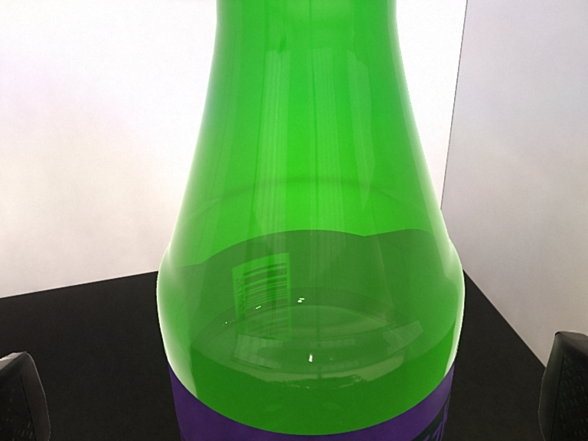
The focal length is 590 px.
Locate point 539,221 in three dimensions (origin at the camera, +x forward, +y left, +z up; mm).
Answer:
(313, -130, -1)

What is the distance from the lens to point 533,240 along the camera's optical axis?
321 millimetres

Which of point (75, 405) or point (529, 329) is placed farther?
point (529, 329)

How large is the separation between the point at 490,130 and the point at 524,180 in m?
0.041

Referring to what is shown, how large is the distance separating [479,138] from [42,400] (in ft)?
0.994

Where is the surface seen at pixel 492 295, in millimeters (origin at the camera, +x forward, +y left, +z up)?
(373, -126, -47)

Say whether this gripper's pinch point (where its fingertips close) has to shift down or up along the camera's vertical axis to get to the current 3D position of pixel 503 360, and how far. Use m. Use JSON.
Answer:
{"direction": "down", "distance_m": 0.043}

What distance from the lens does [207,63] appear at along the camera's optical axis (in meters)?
0.328

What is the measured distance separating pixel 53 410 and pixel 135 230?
11.9 centimetres

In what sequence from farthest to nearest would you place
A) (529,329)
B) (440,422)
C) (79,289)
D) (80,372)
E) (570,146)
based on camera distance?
(79,289), (529,329), (80,372), (570,146), (440,422)

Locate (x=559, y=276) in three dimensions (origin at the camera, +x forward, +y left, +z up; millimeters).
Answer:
(304, -136, -29)

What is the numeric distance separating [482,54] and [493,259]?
123mm

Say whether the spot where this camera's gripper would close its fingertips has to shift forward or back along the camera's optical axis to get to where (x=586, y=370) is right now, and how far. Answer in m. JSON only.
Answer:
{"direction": "back", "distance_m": 0.017}

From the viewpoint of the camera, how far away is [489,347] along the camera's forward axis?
324 mm

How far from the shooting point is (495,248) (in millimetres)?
360

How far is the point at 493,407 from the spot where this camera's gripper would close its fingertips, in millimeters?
207

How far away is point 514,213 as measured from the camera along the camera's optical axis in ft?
1.098

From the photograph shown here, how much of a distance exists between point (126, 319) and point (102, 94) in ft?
0.429

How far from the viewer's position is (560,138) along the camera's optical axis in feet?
0.937

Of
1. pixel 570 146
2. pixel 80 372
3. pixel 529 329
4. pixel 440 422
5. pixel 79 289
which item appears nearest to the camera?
pixel 440 422

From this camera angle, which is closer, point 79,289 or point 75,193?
point 75,193

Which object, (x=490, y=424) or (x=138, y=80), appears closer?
(x=490, y=424)

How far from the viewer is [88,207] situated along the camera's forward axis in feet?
1.168

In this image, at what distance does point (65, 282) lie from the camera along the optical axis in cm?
37.9

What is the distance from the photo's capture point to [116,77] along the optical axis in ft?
1.049

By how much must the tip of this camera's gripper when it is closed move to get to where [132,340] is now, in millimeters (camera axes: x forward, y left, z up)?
(218, 93, -36)

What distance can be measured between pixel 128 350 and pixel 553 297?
0.762 feet
